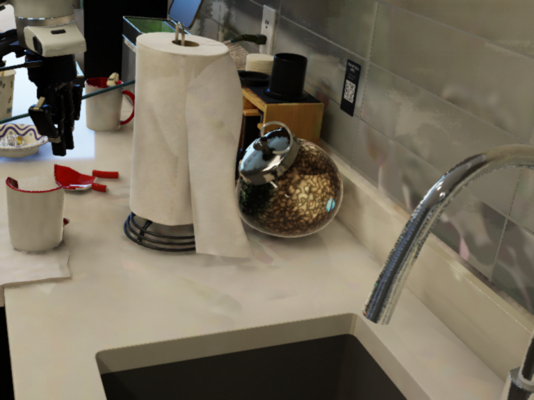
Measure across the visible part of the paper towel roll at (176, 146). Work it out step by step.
Physical span ≈ 17.4 cm
Endpoints: (132, 150), (239, 142)
Span in pixels = √((239 − 132)² + (150 − 142)²) = 107 px
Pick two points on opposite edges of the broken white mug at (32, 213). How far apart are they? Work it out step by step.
Physical span ≈ 8.3 cm
Endpoints: (7, 214), (63, 212)
Span in pixels = √((63 − 7)² + (214 − 212)²) = 56 px
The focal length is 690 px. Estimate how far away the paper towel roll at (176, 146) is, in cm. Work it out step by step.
Distance from the camera = focal length × physical span ÷ span in pixels = 690 × 17.4 ÷ 107 = 112.2 cm
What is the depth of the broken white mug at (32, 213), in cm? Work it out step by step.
Distance from the camera = focal length × physical span ÷ span in pixels = 690 × 8.3 ÷ 56 = 102.3 cm
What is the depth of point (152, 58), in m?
1.017
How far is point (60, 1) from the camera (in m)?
1.015
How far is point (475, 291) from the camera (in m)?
0.951
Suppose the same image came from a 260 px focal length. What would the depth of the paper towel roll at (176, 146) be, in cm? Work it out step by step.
Distance from the camera = focal length × physical span ÷ span in pixels = 260 × 17.4 ÷ 107 = 42.3 cm
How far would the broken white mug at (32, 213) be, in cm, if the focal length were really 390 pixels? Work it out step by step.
Distance from the camera = focal length × physical span ÷ span in pixels = 390 × 8.3 ÷ 56 = 57.8 cm
